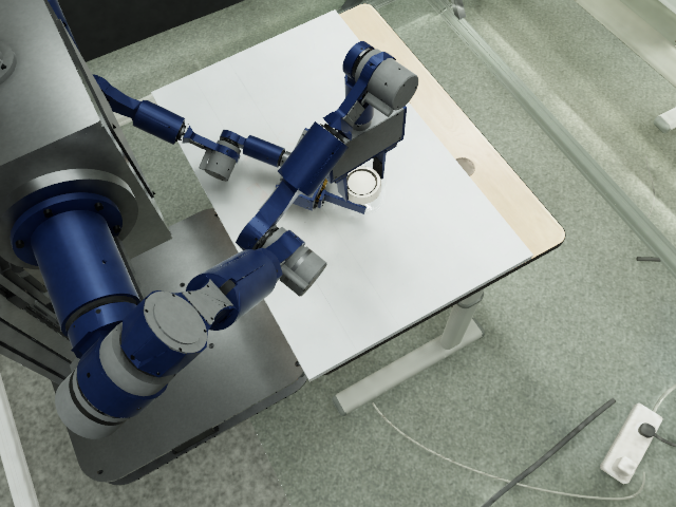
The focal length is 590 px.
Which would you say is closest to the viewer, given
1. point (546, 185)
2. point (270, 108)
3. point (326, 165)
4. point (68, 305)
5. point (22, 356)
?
point (68, 305)

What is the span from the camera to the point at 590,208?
1.903 meters

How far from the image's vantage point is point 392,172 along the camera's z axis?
1.282 meters

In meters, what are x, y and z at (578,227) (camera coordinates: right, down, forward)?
(0.748, -0.081, 1.875)

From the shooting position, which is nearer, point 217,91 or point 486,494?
point 217,91

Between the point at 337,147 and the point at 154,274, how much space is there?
815 millimetres

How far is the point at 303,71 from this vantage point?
141.9cm

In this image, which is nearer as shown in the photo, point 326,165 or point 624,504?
point 326,165

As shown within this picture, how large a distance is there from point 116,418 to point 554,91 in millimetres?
1965

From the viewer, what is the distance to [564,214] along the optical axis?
189.7cm

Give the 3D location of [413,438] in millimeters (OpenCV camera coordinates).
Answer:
(204, 503, 1616)

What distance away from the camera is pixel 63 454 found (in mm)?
1633

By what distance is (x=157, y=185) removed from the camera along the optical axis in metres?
2.012

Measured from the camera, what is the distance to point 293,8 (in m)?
2.351

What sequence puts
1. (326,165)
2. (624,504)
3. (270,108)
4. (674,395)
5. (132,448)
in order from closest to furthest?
1. (326,165)
2. (132,448)
3. (270,108)
4. (624,504)
5. (674,395)

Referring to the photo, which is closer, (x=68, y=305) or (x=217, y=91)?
(x=68, y=305)

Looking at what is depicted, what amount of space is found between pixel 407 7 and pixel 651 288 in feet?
4.465

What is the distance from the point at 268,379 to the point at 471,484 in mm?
639

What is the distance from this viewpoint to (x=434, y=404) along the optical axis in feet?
5.430

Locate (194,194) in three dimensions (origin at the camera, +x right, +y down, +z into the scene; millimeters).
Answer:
(-483, -198, 1989)

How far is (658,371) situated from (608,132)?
815 millimetres

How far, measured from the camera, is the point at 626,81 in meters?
2.117

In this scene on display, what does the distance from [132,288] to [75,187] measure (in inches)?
4.79
